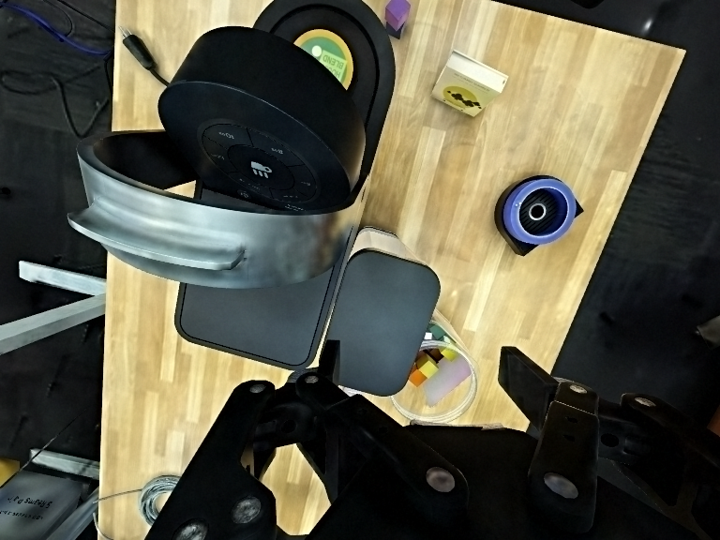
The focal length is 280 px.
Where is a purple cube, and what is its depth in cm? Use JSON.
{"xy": [400, 9], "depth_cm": 39.6}
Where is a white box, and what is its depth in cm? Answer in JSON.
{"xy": [466, 82], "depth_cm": 38.4}
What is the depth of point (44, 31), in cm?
111.5
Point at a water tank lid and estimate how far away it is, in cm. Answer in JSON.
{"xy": [377, 321], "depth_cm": 22.4}
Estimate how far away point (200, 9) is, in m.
0.447
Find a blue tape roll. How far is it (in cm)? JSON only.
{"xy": [512, 209], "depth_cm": 44.5}
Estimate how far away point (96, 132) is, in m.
1.190
